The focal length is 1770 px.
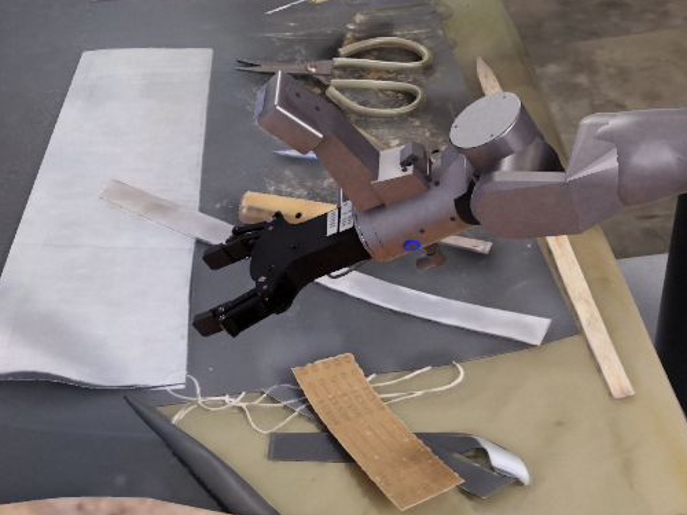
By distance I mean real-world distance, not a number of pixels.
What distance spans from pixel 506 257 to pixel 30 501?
0.53m

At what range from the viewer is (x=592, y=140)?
1256mm

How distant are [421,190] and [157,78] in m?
0.69

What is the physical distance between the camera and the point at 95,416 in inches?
61.58

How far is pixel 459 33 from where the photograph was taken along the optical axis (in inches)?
78.47

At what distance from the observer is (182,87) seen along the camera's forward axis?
1.92 m

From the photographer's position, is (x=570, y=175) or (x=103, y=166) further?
(x=103, y=166)

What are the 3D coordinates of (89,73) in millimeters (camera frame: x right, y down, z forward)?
(-276, -200, 1932)

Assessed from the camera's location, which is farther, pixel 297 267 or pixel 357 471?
pixel 357 471

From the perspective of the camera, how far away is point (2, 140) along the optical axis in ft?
6.05

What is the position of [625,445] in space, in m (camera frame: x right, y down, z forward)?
(0.241, 0.161, 1.511)

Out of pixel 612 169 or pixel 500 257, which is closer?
pixel 612 169

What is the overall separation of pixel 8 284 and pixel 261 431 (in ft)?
1.01

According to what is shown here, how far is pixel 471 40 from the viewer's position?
1.98 m

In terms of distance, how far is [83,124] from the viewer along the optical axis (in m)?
1.86

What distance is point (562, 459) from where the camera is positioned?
1505mm

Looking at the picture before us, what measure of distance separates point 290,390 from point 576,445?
0.848 ft
